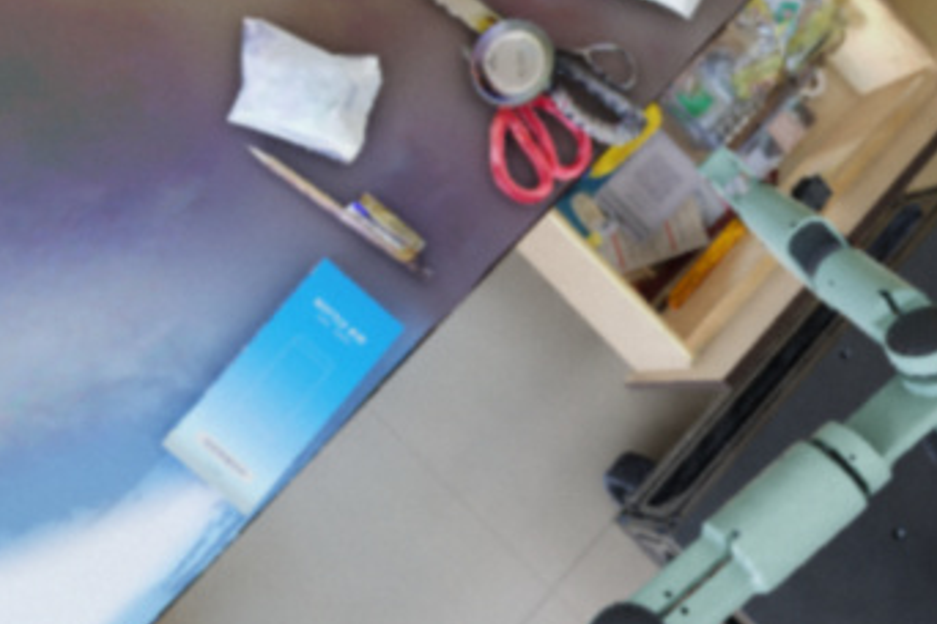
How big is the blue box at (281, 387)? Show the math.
Physical size: about 17.4 cm
Opposite edges: (205, 478), (364, 291)
Apparent size = sqrt((364 - 205)^2 + (478 - 291)^2) = 245 px
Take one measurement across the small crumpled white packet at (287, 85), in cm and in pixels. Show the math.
Physical size: about 9.9 cm
Opposite edges: (243, 71), (366, 112)
Apparent size = sqrt((366 - 243)^2 + (112 - 71)^2) = 130 px
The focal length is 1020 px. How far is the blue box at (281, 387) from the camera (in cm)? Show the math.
Distance = focal length * physical size / apparent size = 1020 * 17.4 / 245 = 72.4 cm
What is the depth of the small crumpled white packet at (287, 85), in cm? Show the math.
Distance = focal length * physical size / apparent size = 1020 * 9.9 / 130 = 77.7 cm
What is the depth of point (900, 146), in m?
1.077
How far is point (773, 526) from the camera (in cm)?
70.3
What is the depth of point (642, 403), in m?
1.375
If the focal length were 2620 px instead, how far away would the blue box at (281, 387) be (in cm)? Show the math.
Distance = focal length * physical size / apparent size = 2620 * 17.4 / 245 = 186.1 cm
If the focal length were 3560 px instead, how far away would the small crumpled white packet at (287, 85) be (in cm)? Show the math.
Distance = focal length * physical size / apparent size = 3560 * 9.9 / 130 = 271.1 cm
